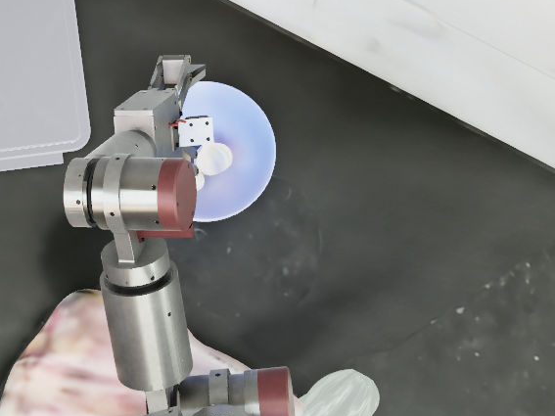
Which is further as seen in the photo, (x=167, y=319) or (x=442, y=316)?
(x=442, y=316)

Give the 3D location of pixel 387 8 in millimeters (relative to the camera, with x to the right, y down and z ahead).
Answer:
(109, -198, 2427)

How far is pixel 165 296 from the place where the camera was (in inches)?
87.72

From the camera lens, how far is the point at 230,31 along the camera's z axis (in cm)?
267.9

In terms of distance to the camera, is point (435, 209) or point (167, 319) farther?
point (435, 209)

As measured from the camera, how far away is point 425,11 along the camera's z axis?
2375 mm

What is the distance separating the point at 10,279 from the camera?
2616 mm

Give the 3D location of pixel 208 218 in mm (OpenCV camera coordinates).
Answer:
(-72, 11, 2566)

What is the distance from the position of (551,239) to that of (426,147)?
0.169m

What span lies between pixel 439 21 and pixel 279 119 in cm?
33.1

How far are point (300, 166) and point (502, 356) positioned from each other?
299mm

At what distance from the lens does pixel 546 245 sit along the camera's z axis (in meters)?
2.646

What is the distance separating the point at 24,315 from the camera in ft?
8.561

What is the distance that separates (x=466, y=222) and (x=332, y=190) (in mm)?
149

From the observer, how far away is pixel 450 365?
8.586 feet

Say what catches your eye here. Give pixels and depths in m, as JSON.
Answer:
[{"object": "garlic", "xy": [221, 157], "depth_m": 2.608}]

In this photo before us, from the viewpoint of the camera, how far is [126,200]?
216.8cm
